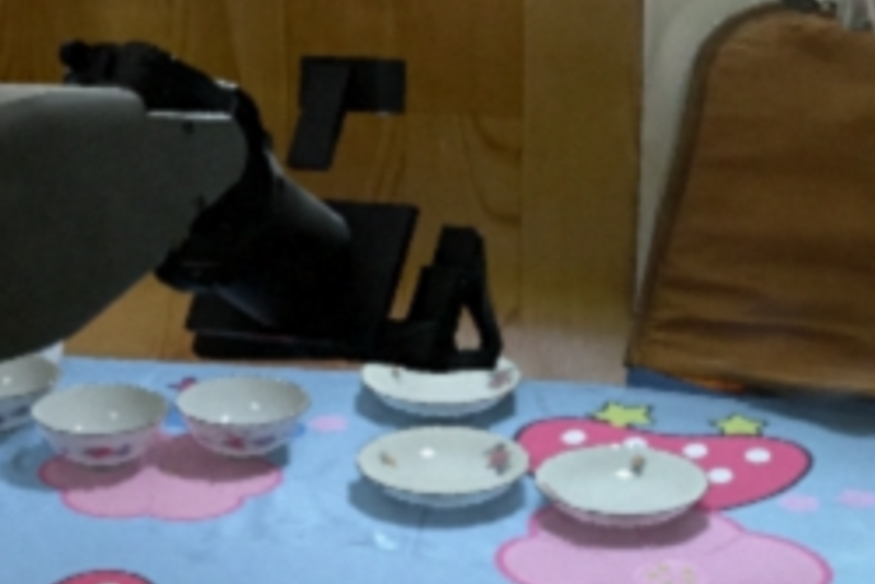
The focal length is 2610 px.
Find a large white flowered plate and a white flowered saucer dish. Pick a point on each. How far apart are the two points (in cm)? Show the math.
Large white flowered plate: at (638, 491), depth ≈ 173.1 cm
White flowered saucer dish: at (484, 463), depth ≈ 175.6 cm
Gap in the image plane ≈ 10.6 cm
Depth gap = 175.6 - 173.1 = 2.5 cm
Distance = √(gap in the image plane² + depth gap²) = √(10.6² + 2.5²) = 10.9 cm
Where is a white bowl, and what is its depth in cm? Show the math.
Location: (225, 417)
Edges: (182, 417), (301, 417)
Size in pixels = 301 - 182 = 119 px
True size ≈ 7.7 cm
Distance from the camera = focal length × true size / size in pixels = 2610 × 7.7 / 119 = 168.9 cm
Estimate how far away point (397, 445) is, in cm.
175.8
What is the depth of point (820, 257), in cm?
195.2
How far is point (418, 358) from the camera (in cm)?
111.6
